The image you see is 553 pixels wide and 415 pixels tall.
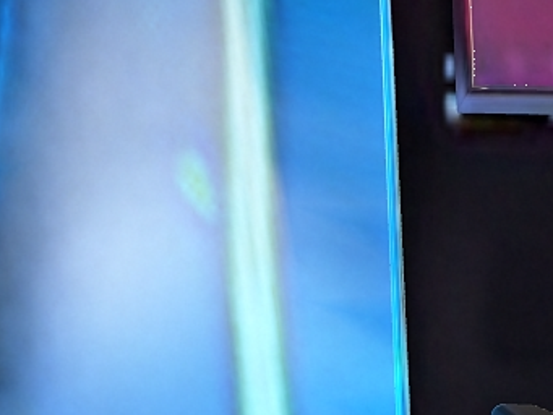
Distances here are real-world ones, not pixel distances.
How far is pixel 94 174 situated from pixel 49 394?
0.087ft

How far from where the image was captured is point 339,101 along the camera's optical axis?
0.125 m

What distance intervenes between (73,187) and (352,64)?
3.7cm

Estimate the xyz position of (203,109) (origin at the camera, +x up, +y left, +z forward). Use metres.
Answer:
(0.012, 0.009, 0.127)

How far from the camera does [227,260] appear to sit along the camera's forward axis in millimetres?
123

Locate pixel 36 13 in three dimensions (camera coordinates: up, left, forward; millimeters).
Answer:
(25, 31, 128)

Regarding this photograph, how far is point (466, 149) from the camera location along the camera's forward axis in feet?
0.443

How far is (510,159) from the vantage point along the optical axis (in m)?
0.135

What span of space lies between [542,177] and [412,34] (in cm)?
2.4

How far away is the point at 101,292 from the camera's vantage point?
12.1cm

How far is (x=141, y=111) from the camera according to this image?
12.6cm

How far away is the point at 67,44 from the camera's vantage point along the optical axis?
128 mm

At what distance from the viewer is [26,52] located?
0.127 meters

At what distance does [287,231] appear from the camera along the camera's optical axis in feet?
0.407

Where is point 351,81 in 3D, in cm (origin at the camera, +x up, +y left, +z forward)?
(1.5, -0.9, 12.4)
